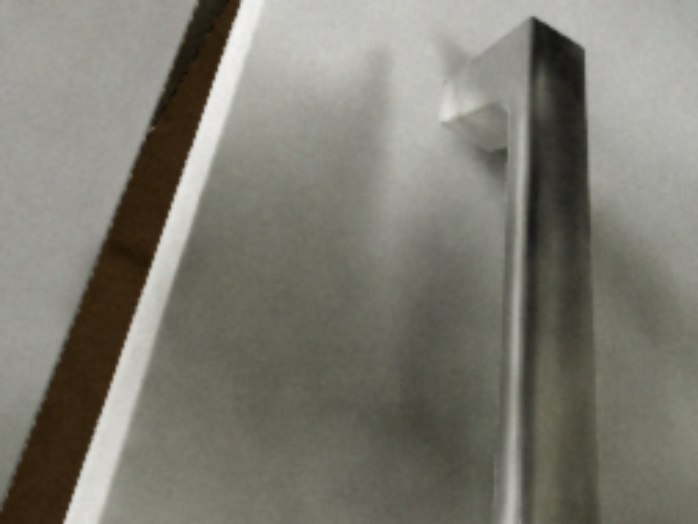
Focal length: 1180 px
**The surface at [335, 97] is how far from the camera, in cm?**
roughly 19.8 centimeters

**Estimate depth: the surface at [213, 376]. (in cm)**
roughly 15.0 centimeters

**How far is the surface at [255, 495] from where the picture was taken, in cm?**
roughly 14.2 centimeters

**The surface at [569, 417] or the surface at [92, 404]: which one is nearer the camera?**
the surface at [569, 417]

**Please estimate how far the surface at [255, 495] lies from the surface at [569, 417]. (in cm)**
roughly 3.8 centimeters

